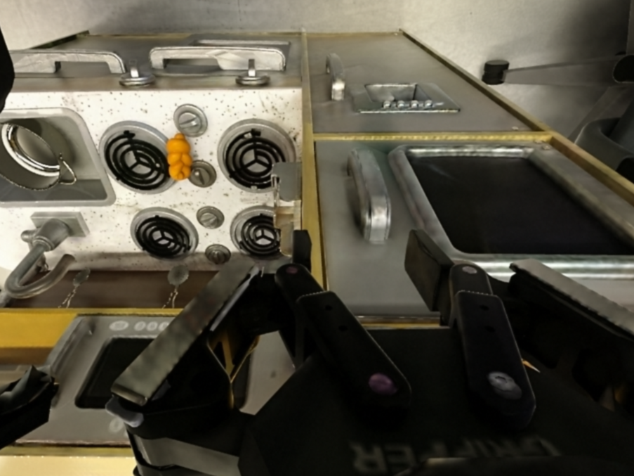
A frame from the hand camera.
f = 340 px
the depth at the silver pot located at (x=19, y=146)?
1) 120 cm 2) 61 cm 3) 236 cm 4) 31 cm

2)

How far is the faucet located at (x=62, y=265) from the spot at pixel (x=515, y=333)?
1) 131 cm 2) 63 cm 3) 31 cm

2)

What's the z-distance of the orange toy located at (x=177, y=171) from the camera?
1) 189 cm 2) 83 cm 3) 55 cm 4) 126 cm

3)

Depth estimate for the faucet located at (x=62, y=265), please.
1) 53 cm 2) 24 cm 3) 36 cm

1)

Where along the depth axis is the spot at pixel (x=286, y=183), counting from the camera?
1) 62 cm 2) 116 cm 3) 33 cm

3)

